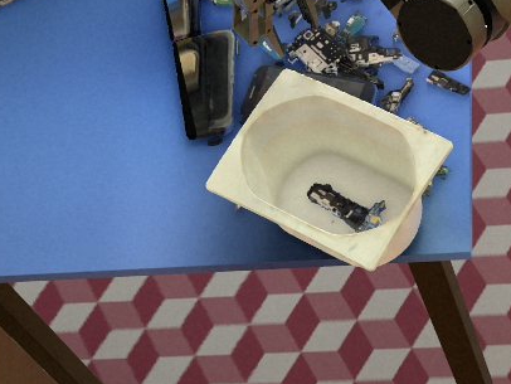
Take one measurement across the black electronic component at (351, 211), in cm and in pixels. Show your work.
Real size ≈ 8.5 cm
Opposite edges: (308, 198), (382, 220)
Size in the image = √((382 − 308)² + (220 − 198)²) = 77 px
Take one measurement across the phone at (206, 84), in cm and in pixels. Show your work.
Real size ≈ 6.3 cm
Opposite edges: (178, 89), (234, 80)
Size in the image = √((234 − 178)² + (89 − 80)²) = 57 px
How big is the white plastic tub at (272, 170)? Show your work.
Real size ≈ 20.2 cm
Opposite edges: (243, 124), (421, 213)
Size in the image = √((421 − 243)² + (213 − 124)²) = 199 px
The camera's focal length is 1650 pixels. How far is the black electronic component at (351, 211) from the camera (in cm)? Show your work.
Depth = focal length × real size / size in the image = 1650 × 8.5 / 77 = 182.1 cm
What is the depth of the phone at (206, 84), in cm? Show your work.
Depth = focal length × real size / size in the image = 1650 × 6.3 / 57 = 182.4 cm
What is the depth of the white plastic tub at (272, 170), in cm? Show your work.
Depth = focal length × real size / size in the image = 1650 × 20.2 / 199 = 167.5 cm
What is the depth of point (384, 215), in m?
1.699
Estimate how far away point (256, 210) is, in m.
1.626
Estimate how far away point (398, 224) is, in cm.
157.9
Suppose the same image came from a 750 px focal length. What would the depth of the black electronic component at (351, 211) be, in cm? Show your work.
Depth = focal length × real size / size in the image = 750 × 8.5 / 77 = 82.8 cm
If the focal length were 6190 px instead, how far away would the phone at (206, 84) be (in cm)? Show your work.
Depth = focal length × real size / size in the image = 6190 × 6.3 / 57 = 684.2 cm
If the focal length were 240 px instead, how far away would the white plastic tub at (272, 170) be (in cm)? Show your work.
Depth = focal length × real size / size in the image = 240 × 20.2 / 199 = 24.4 cm
